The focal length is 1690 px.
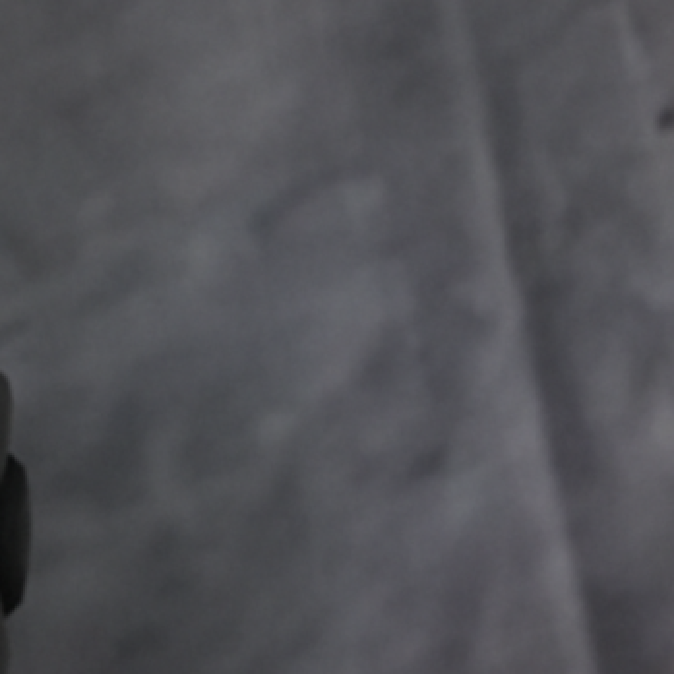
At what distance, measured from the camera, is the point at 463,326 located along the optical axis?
0.277m

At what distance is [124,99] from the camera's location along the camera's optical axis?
0.281m

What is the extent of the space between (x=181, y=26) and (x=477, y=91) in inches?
1.98

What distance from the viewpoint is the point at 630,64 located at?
277 millimetres

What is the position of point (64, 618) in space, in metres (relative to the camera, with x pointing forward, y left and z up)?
(0.279, 0.045, -0.046)

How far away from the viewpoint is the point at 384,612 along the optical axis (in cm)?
27.6

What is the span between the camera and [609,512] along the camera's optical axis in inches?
10.80

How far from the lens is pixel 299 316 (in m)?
0.279

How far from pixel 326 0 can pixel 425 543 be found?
0.091 m

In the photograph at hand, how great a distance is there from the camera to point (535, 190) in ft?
0.909

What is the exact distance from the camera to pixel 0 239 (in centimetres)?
28.2

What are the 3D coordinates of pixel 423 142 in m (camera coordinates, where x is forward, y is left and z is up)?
(0.278, -0.014, 0.032)

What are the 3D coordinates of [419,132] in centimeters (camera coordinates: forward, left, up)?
(27.8, -1.4, 3.4)

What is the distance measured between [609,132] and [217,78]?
65 millimetres

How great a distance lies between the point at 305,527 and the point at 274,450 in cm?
1.4

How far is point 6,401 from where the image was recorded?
11.0 centimetres
